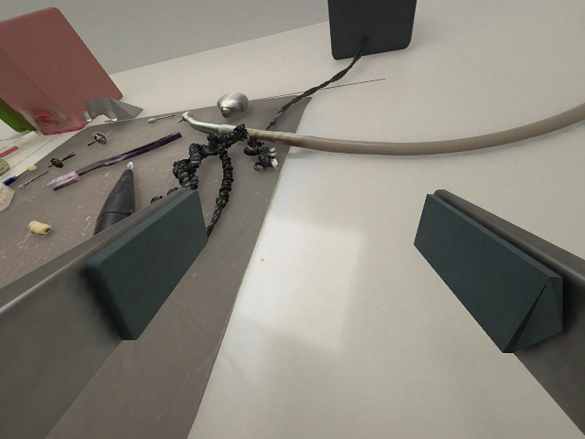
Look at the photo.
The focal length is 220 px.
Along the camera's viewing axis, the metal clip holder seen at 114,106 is 412 millimeters out.
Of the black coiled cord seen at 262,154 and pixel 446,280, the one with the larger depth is the black coiled cord seen at 262,154.
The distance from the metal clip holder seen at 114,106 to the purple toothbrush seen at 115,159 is 170 millimeters.
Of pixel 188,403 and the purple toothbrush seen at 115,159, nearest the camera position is pixel 188,403.
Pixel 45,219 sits 277 millimeters from the camera.
